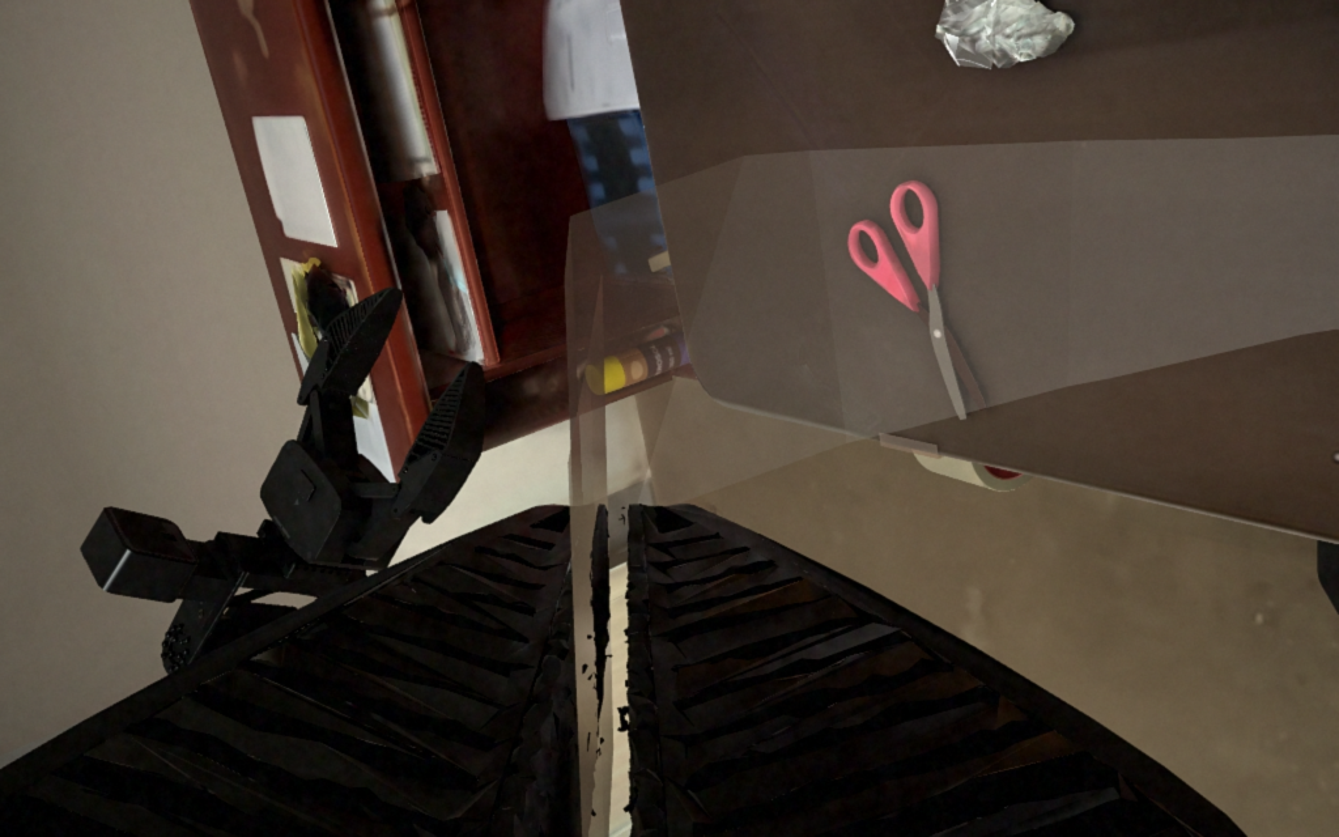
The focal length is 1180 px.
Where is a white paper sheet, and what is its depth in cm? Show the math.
Position in the image: (296, 158)
Edge pixels: (276, 116), (309, 241)
Size in pixels = √((309 − 276)² + (241 − 116)²) = 129 px
True size ≈ 17.4 cm
Distance = focal length × true size ÷ size in pixels = 1180 × 17.4 ÷ 129 = 159.2 cm
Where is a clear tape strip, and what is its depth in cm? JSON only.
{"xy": [1055, 284], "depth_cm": 21.4}
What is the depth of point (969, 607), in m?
1.887
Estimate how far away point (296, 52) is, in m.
1.471
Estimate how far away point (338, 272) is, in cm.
161.7
